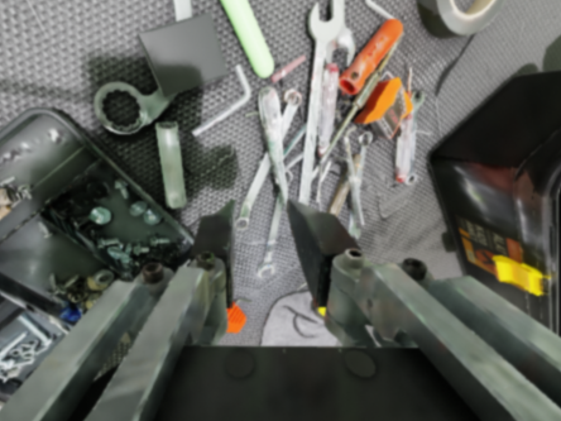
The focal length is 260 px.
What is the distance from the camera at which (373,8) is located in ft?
0.839

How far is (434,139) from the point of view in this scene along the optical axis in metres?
0.367

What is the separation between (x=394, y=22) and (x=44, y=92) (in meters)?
0.299

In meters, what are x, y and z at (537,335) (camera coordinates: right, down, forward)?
(0.037, 0.019, 0.047)

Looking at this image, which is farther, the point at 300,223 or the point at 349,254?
the point at 300,223

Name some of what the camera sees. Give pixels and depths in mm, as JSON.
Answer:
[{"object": "long combination wrench", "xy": [322, 34], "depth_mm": 232}, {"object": "grey tube socket", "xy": [177, 199], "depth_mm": 215}, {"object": "small ring wrench", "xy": [249, 195], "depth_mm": 260}, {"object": "small grey box", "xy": [181, 60], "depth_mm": 179}, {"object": "clear screwdriver", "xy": [327, 105], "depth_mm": 254}]

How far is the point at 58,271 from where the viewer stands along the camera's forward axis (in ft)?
0.651

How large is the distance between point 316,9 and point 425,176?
0.258 metres

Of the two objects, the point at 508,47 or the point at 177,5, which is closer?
the point at 177,5

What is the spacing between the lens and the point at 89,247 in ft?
0.636

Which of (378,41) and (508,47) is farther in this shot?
(508,47)

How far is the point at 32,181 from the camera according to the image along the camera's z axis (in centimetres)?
16.7

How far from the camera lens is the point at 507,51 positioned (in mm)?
367

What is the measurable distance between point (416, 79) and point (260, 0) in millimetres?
196

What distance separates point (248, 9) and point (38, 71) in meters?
0.158

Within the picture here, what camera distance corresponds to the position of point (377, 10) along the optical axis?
258 mm

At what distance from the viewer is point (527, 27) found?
0.367 m

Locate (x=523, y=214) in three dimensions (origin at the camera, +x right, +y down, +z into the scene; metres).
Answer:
(0.234, 0.003, 0.308)
